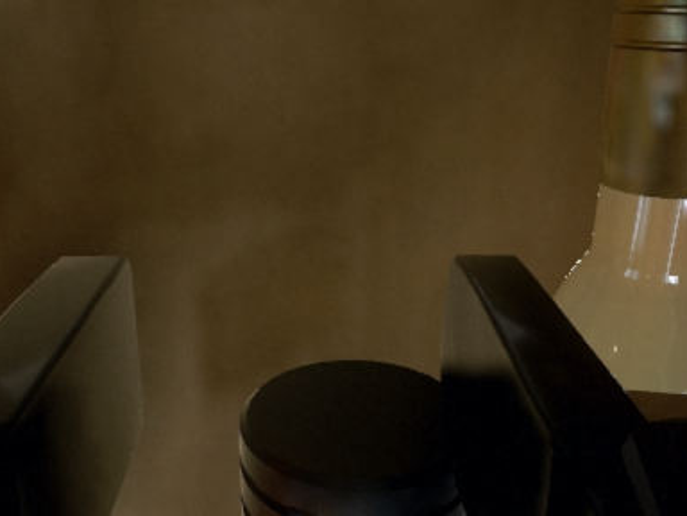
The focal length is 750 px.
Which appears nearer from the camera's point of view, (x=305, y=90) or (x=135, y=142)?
(x=135, y=142)

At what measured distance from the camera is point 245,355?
129 millimetres

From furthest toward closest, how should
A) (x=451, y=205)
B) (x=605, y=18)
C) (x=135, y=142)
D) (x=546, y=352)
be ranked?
1. (x=605, y=18)
2. (x=451, y=205)
3. (x=135, y=142)
4. (x=546, y=352)

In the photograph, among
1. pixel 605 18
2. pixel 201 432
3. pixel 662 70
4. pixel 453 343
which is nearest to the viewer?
pixel 453 343

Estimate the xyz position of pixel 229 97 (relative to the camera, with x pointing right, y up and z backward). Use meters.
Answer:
(-0.017, 0.024, -0.113)

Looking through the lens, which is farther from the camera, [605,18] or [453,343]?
[605,18]

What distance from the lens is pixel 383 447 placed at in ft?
0.283

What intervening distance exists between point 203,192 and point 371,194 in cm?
4.2

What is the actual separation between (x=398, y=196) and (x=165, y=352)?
60 mm

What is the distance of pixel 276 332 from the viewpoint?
0.134 metres

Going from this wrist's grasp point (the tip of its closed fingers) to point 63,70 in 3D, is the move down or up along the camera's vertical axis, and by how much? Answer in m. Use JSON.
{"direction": "up", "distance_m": 0.033}

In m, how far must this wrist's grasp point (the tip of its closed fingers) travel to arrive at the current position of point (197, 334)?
0.038

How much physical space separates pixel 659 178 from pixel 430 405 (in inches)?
3.30

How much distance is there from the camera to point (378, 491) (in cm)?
8.0

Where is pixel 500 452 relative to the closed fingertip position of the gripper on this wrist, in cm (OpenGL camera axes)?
(1.9, -0.6, 2.4)

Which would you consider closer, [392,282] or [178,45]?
[178,45]

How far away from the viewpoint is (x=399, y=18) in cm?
14.0

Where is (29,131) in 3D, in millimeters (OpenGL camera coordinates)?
(-39, 16, -90)

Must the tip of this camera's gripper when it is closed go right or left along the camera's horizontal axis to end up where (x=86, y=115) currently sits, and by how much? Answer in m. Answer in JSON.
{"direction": "left", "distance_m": 0.027}

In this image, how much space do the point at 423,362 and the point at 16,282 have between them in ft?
0.342

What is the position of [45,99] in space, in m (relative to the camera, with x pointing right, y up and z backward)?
(-0.037, 0.020, -0.091)

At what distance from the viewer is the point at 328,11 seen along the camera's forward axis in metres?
0.125

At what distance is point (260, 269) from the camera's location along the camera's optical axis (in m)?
0.127

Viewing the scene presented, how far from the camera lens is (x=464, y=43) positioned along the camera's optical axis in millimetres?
158

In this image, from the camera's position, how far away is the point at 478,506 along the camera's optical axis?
68 mm

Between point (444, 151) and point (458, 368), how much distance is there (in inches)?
3.63
